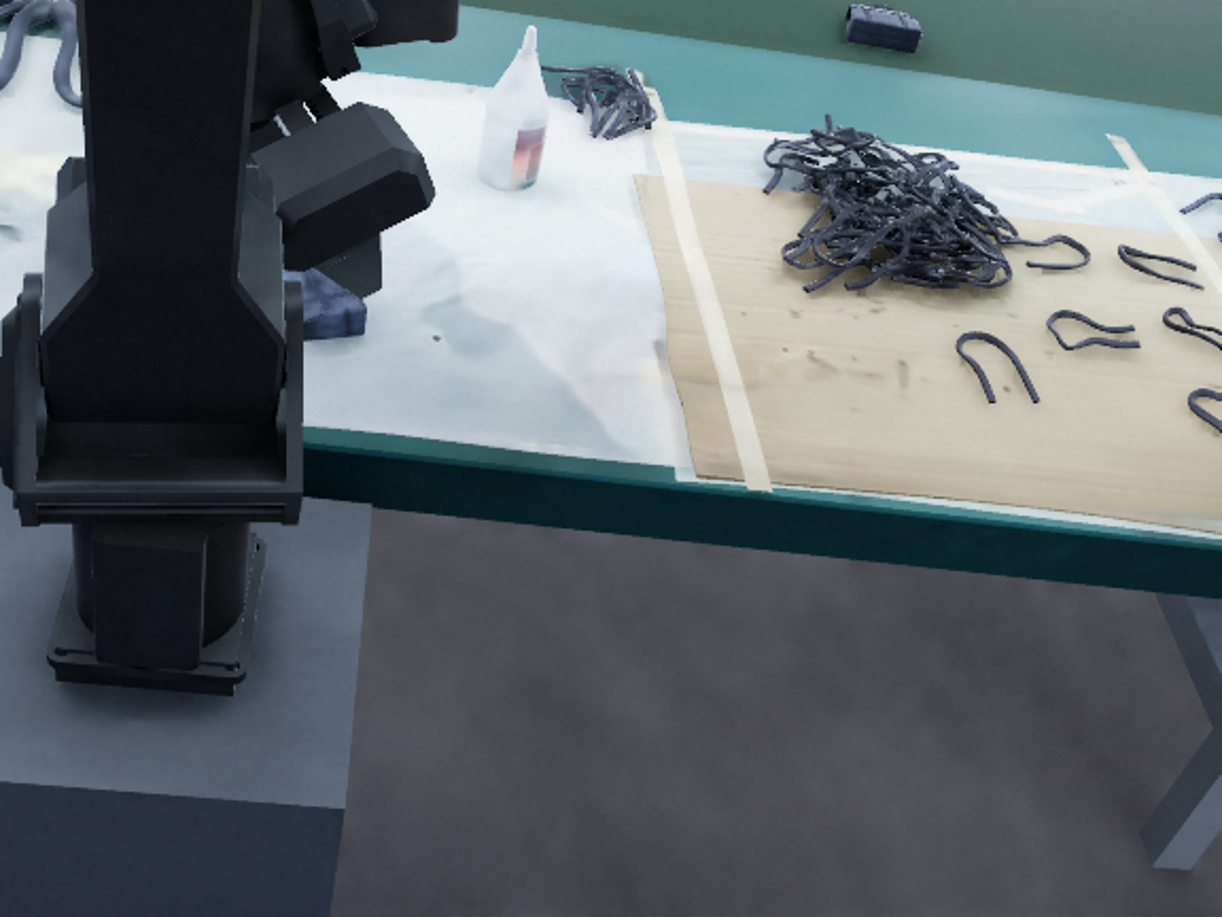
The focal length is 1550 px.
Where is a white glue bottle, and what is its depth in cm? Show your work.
Position in the image: (503, 147)
Opposite edges: (504, 190), (527, 55)
Size in the image = sqrt((527 - 504)**2 + (190 - 55)**2) = 137 px
True size ~ 7.0 cm
Depth = focal length * true size / size in the image = 1550 * 7.0 / 137 = 79.2 cm
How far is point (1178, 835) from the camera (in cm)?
143.6
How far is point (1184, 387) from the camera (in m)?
0.75
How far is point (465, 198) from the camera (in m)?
0.77
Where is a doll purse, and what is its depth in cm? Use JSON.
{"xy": [892, 24], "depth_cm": 97.5}
